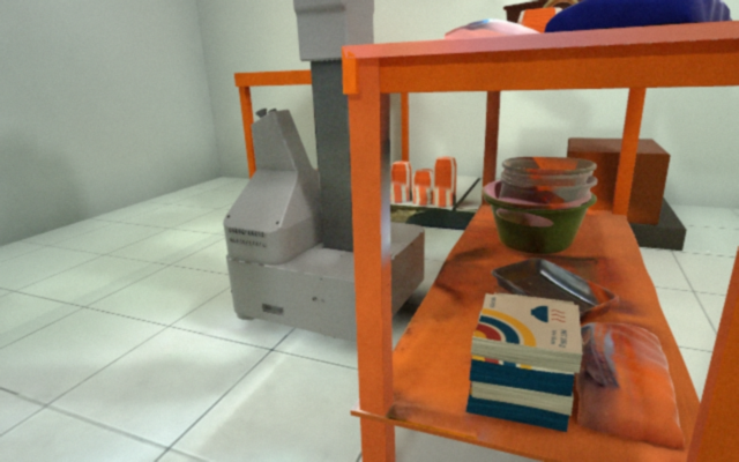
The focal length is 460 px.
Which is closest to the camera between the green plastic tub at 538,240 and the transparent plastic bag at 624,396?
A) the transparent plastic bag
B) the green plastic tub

A) the transparent plastic bag

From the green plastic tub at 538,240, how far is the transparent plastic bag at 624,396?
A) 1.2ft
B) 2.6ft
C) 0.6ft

B) 2.6ft

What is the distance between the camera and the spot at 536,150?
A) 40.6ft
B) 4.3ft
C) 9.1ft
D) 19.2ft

C) 9.1ft

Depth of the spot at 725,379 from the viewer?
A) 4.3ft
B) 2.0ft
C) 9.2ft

B) 2.0ft

